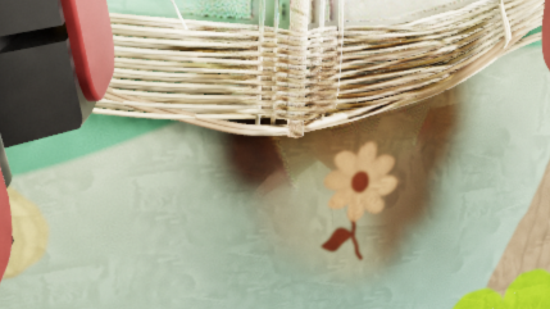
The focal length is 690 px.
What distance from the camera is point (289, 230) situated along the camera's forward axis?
19.09 inches

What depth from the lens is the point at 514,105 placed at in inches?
19.94

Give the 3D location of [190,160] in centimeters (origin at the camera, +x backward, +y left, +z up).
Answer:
(-45.4, 5.4, -0.4)

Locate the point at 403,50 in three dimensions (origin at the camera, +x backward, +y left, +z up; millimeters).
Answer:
(-462, -86, 69)

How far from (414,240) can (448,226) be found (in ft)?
0.10

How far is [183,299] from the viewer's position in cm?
47.8

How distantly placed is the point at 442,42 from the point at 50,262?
0.965 feet

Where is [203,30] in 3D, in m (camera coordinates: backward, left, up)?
(-0.431, 0.043, 0.075)

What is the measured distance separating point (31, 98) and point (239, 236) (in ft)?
1.15

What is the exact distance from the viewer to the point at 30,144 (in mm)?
426

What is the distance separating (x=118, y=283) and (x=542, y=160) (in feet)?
1.08

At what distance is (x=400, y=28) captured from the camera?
0.46 m

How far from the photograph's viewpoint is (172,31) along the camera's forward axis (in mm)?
421

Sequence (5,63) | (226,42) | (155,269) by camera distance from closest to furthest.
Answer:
(5,63), (226,42), (155,269)

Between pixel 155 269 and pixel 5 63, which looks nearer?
pixel 5 63

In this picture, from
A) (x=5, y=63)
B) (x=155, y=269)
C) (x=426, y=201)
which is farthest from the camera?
(x=426, y=201)

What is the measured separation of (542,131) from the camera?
51.9cm

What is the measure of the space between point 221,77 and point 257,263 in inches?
5.31

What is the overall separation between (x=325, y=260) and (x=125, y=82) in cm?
18.9

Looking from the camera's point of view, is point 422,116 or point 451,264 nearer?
point 422,116

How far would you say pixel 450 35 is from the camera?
47.4 cm

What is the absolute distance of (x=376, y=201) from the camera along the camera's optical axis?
1.631 feet
